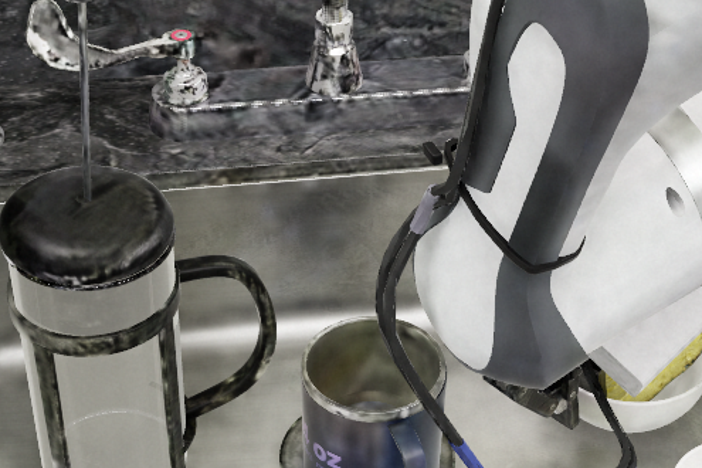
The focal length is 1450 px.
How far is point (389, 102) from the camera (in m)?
0.971
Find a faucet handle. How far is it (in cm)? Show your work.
Position in the image: (47, 16)
Edges: (52, 1), (52, 66)
Apparent span = 66 − 1 = 65 px
Real span ≈ 4.2 cm
Depth = focal length × real span ÷ apparent span = 1450 × 4.2 ÷ 65 = 93.7 cm
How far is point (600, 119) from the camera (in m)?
0.497
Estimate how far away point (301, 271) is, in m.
1.013
